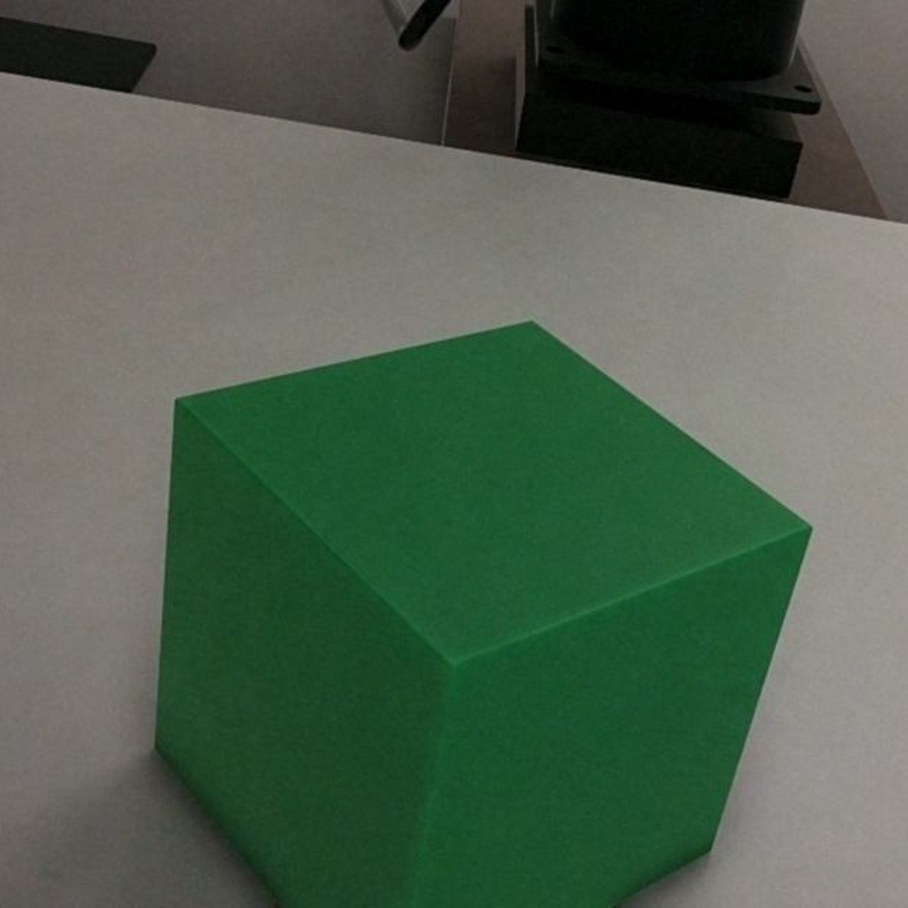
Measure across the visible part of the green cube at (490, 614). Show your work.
True size ≈ 7.0 cm
Opposite edges: (162, 614), (785, 614)
Apparent size = 785 − 162 = 623 px
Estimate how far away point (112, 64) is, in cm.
47.0
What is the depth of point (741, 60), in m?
0.43
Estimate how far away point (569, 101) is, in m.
0.43
